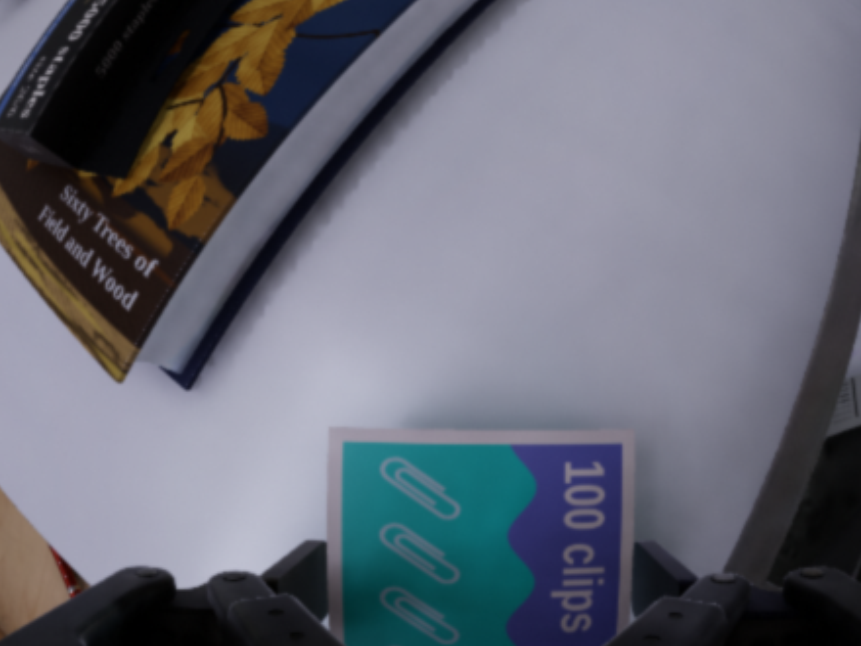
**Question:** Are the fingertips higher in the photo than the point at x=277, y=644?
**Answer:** yes

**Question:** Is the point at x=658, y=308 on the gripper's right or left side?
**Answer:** right

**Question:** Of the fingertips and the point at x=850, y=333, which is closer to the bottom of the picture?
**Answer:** the fingertips

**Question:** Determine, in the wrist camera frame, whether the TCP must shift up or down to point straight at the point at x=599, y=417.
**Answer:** up

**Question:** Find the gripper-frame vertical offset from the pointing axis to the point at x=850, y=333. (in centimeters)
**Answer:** up by 7.5

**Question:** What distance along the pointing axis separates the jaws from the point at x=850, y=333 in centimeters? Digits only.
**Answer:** 2.2

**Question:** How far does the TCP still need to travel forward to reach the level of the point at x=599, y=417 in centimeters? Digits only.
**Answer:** 2.1

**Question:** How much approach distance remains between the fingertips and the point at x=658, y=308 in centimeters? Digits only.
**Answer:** 2.4

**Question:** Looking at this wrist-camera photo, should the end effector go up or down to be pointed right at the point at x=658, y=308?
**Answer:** up

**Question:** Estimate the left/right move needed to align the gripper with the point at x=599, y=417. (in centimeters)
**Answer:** right by 3.9

